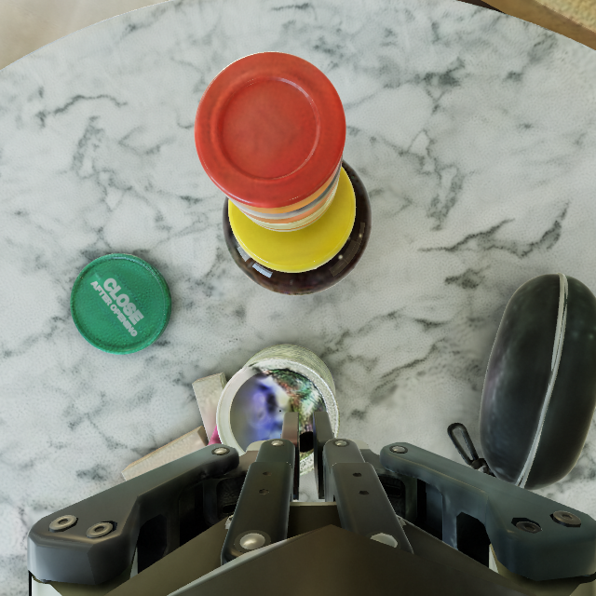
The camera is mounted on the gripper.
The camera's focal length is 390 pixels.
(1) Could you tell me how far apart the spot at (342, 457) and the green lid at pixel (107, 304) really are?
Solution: 10.9 inches
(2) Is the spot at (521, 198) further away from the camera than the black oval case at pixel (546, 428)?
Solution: yes
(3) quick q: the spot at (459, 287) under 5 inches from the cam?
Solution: no
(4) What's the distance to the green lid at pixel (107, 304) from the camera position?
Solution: 13.0 inches
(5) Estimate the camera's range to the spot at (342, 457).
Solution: 4.8 inches
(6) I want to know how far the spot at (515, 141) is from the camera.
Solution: 12.3 inches
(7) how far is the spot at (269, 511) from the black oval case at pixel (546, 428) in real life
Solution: 9.3 inches
